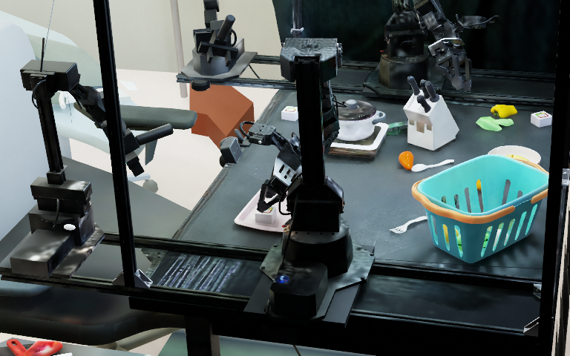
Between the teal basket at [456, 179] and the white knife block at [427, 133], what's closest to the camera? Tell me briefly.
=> The teal basket, it seems.
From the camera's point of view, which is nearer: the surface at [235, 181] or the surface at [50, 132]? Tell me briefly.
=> The surface at [50, 132] is closest.
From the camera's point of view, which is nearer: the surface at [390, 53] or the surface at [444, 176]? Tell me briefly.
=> The surface at [444, 176] is nearer.
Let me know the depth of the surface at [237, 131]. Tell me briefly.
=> It's 262 cm away.
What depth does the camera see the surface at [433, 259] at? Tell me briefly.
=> Roughly 215 cm from the viewpoint.
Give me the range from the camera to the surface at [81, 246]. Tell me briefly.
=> 219 cm from the camera.
